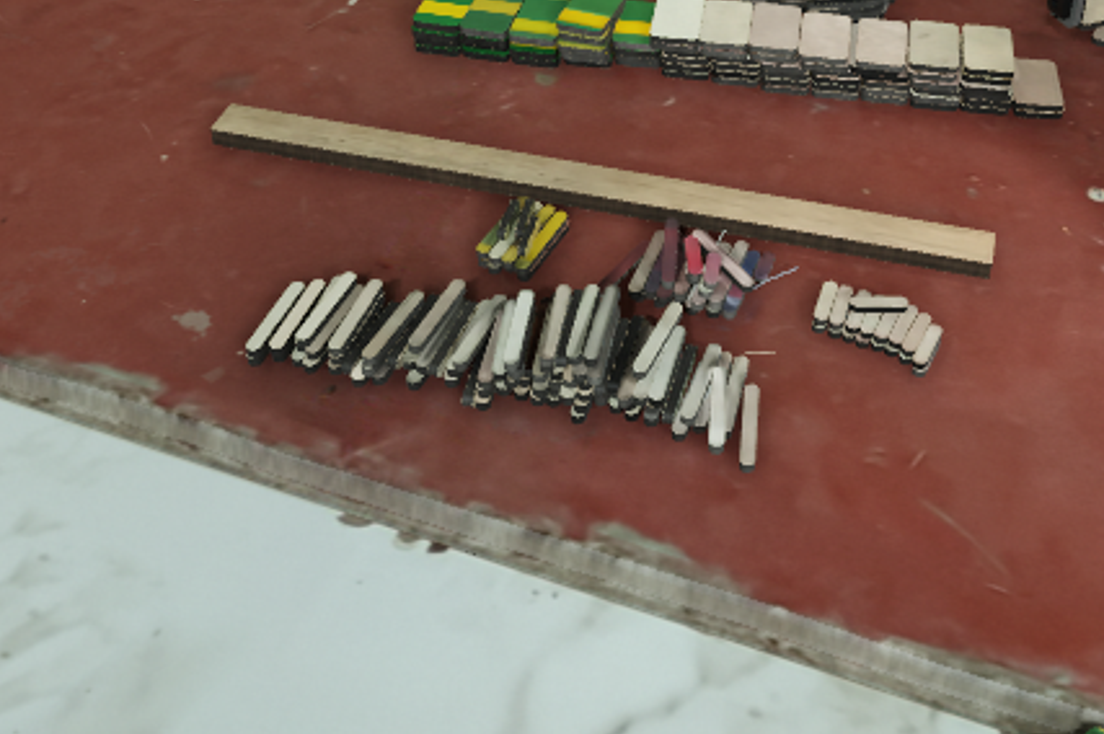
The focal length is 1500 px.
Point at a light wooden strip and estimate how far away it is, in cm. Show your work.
Position in the image: (968, 244)
Edge pixels: (212, 124), (992, 256)
Span in the image = sqrt((992 - 212)^2 + (256 - 124)^2) = 791 px
Physical span ≈ 42.0 cm
Depth = focal length * physical span / span in the image = 1500 * 42.0 / 791 = 79.6 cm
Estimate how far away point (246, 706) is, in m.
0.56
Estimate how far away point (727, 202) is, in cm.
77.8
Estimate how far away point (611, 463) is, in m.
0.65
